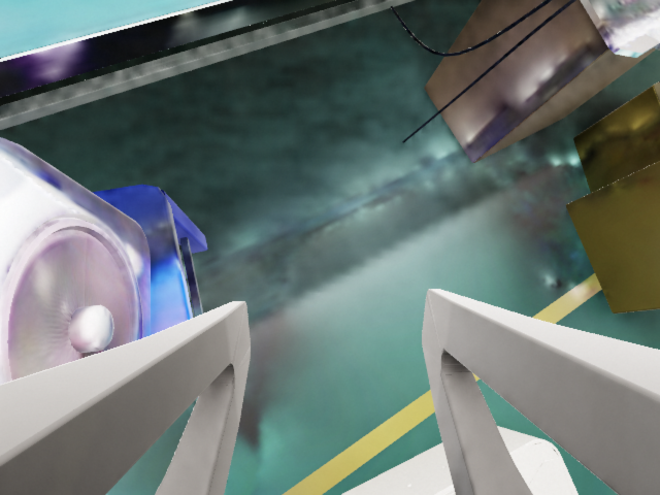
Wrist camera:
Distance of point 504,377 from the lens?
Approx. 0.049 m.

Distance of point 488,483 from the lens?
Approx. 0.060 m.

Distance of point 434,464 from the lens?
Approx. 0.806 m.

Distance of point 387,463 from the lens?
Approx. 0.922 m.

Distance of point 347,426 from the lens?
Approx. 0.926 m.

Distance of point 505,255 from the lens?
Approx. 1.137 m.

